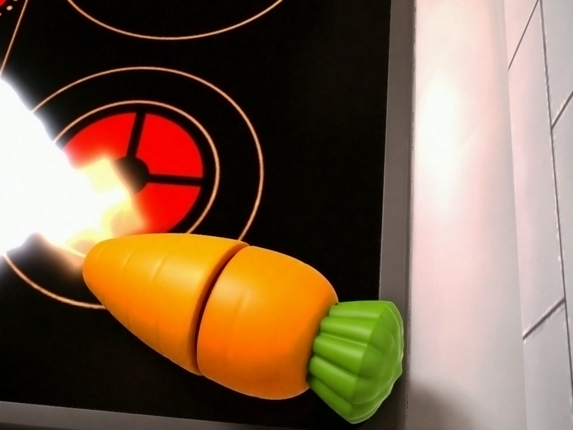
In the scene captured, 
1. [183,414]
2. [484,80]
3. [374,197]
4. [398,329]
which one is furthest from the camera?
[484,80]

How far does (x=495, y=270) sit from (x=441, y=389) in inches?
1.62

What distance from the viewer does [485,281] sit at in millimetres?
204

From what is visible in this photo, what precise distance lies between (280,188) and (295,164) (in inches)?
0.41

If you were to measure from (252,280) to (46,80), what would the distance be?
0.418ft

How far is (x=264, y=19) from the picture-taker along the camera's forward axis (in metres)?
0.249

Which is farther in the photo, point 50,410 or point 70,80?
point 70,80

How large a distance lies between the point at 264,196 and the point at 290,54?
0.059 m

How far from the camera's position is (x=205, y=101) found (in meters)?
0.234

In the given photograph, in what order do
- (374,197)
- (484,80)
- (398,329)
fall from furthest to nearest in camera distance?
(484,80), (374,197), (398,329)

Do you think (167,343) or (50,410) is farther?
(50,410)

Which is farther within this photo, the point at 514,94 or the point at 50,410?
the point at 514,94

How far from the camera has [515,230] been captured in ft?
0.693

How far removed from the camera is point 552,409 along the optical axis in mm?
166

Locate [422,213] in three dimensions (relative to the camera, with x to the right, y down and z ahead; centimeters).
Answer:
(4.4, -0.1, 21.5)

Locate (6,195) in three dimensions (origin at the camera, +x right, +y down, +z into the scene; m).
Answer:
(-0.092, -0.007, 0.220)

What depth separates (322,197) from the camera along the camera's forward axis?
0.706 feet

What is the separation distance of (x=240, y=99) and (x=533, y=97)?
0.316 feet

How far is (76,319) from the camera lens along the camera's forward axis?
0.656ft

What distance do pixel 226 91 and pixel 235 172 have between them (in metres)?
0.033

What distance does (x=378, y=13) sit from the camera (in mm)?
248

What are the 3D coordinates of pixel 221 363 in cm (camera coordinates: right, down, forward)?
(-1.6, 3.6, 16.2)

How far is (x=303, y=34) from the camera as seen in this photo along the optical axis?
24.5cm
